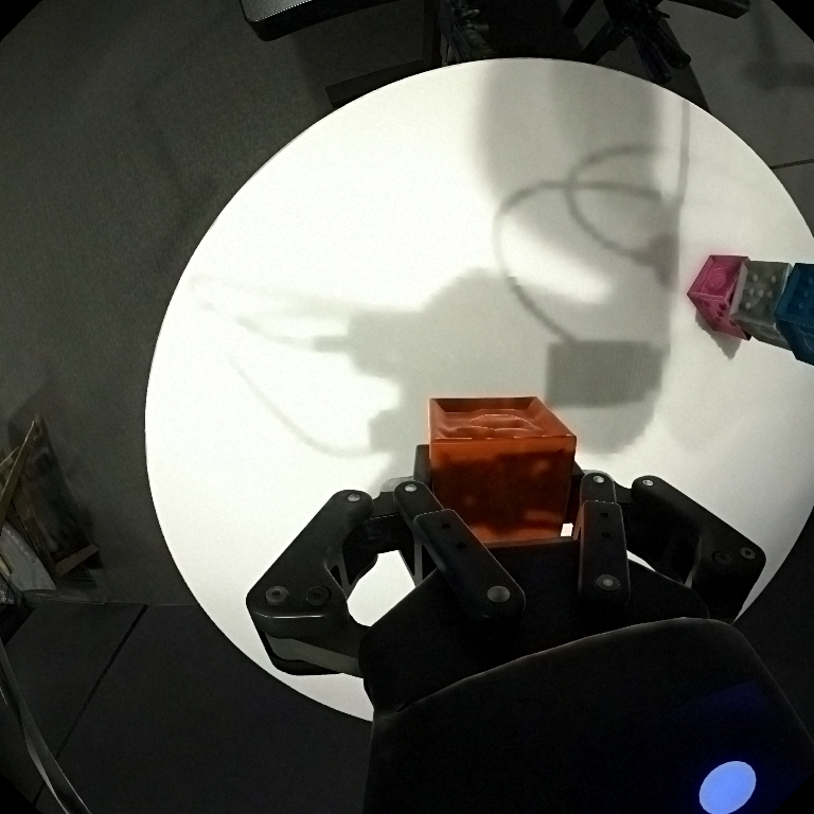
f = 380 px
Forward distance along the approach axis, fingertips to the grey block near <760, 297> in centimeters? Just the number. 6.5
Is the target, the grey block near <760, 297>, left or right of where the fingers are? right
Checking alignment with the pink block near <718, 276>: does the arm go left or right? right
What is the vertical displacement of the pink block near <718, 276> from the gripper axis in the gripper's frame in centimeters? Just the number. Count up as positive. +11.0
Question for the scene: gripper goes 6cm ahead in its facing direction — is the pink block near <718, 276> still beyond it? yes
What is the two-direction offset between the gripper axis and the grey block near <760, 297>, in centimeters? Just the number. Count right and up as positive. [+23.3, +9.6]
